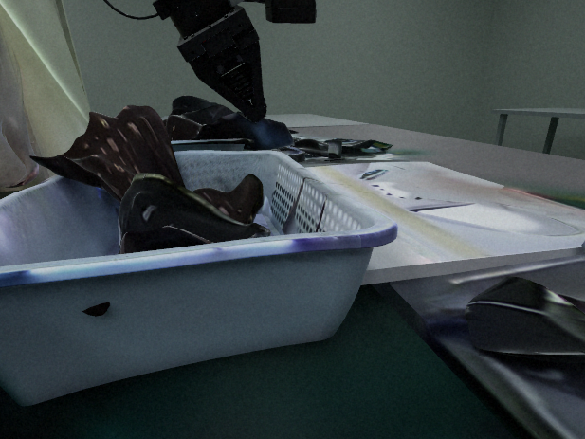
Let me know the depth of the black flat material at (525,316). Give it in centimeters. A rough figure will do. Answer in a sentence. -> From the viewpoint of this photo, the black flat material at (525,316) is 26 centimeters away.
What's the camera-distance offset of the surface at (17,201) beyond the surface at (89,368) in centimeters? A rough figure will do. Answer in a sentence. -> In this image, the surface at (17,201) is behind the surface at (89,368) by roughly 8 centimeters.
the surface at (497,320) further than 20 centimeters from cam
Write 1 for yes and 0 for no. -> 1
Find which of the surface at (288,135) and the surface at (248,62) lies farther from the camera. Answer in a sentence. -> Comparing how far the surface at (288,135) and the surface at (248,62) are from the camera, the farther is the surface at (288,135).
Determine whether the surface at (292,296) is located at a distance greater than 10 centimeters from the camera. Write 1 for yes and 0 for no. -> 1
The surface at (199,153) — depth in centimeters? A rough figure will do. Answer in a sentence. -> The surface at (199,153) sits 54 centimeters from the camera.
